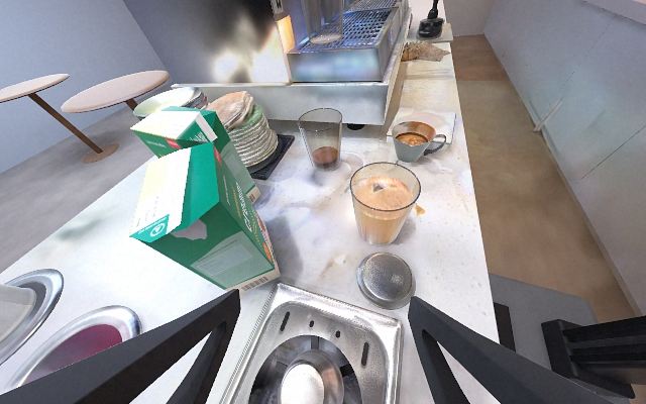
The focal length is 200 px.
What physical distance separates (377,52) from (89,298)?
0.570 metres

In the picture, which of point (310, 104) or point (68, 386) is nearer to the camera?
point (68, 386)

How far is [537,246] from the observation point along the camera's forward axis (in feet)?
3.529

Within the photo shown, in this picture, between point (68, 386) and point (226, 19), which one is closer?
point (68, 386)

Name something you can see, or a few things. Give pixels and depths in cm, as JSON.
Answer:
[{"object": "round steel lid", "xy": [398, 285], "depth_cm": 23.0}, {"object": "small steel espresso pitcher", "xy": [410, 141], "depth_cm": 36.9}, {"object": "glass", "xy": [319, 135], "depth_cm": 32.0}]

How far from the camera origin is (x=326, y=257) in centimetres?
27.8

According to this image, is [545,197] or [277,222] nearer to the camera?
[277,222]

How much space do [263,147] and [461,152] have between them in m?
0.388

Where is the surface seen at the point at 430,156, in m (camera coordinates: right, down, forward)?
(0.208, -0.089, 0.383)

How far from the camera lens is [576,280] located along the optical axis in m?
0.955

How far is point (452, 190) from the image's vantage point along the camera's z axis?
32.4 cm

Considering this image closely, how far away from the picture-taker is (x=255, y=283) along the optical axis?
0.829ft

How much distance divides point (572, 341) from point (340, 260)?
88.1 cm

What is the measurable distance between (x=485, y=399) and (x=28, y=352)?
1.691 ft

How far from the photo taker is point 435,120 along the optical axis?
1.374ft

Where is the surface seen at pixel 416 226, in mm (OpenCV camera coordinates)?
(137, 36, 290)

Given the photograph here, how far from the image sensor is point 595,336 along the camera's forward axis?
1.801 ft

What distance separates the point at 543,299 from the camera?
757 millimetres
